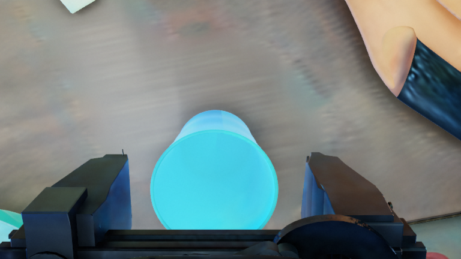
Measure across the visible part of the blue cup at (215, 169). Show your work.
Physical span ≈ 4.2 cm
Opposite edges: (153, 169), (274, 169)
Span in the image = 274 - 153 = 121 px
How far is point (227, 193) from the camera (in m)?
0.220
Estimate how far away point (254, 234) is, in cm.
13.1
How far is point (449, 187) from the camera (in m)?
0.242
